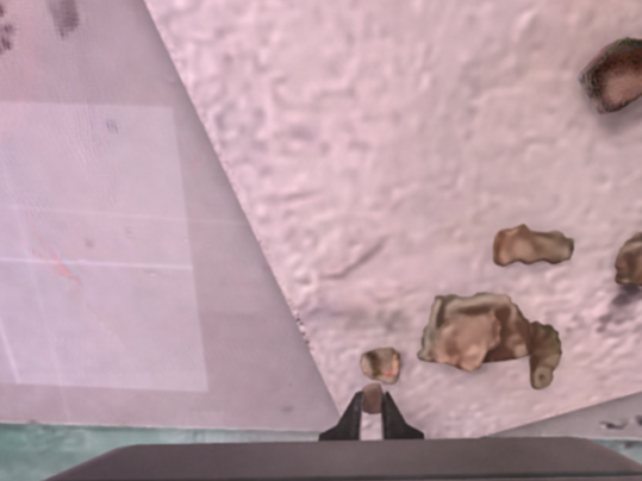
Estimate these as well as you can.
Input: farther from camera: the surface at (621, 474) or the surface at (412, 104)?
1) the surface at (412, 104)
2) the surface at (621, 474)
Output: 1
Input: So which is further, the surface at (163, 110) or the surface at (477, 113)?
1) the surface at (477, 113)
2) the surface at (163, 110)
Output: 2
Input: Give the depth of the surface at (192, 403) relative to the camera.
1) 19 centimetres
2) 31 centimetres
3) 49 centimetres
Output: 1
Input: Nearer to camera: the surface at (241, 10), or the surface at (53, 272)?
1) the surface at (241, 10)
2) the surface at (53, 272)
Output: 1
